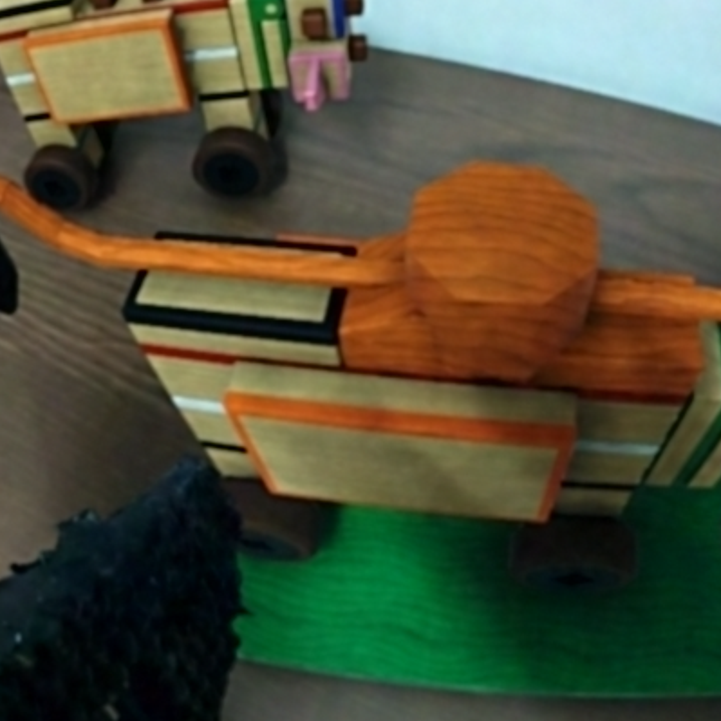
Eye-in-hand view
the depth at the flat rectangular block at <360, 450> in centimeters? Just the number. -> 20.2
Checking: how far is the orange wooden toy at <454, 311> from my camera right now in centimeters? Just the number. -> 15.5
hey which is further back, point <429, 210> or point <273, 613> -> point <273, 613>
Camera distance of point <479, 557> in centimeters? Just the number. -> 30.0
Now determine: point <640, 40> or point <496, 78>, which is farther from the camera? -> point <496, 78>
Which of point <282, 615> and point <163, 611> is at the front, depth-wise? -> point <163, 611>
